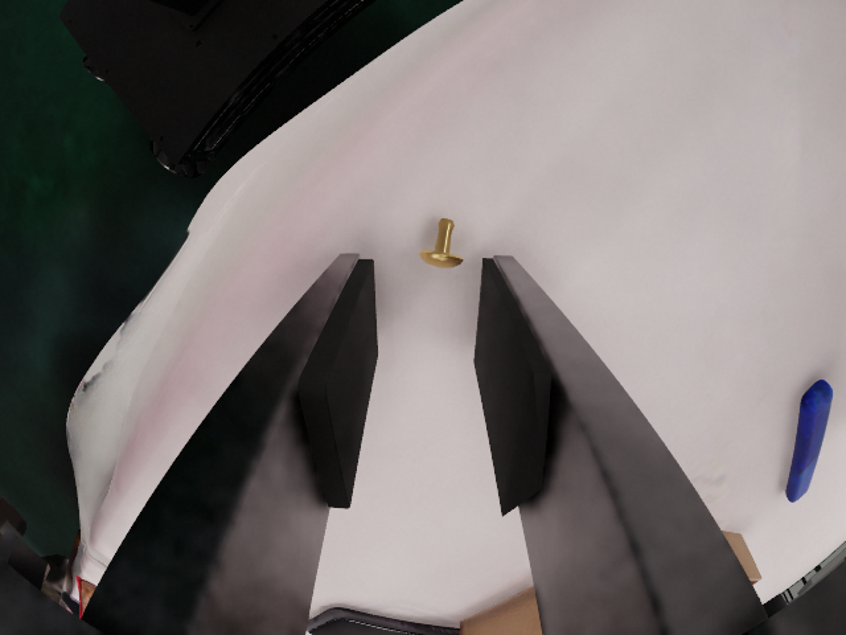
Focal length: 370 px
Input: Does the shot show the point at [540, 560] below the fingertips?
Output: yes
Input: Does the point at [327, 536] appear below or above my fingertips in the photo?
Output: below
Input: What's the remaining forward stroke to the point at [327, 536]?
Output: 0.006 meters
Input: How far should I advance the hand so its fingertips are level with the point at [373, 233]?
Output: 0.005 meters
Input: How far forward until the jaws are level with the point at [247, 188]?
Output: 0.082 meters
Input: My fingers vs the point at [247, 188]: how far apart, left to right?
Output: left 0.077 meters
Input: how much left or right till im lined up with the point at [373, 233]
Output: left 0.011 meters
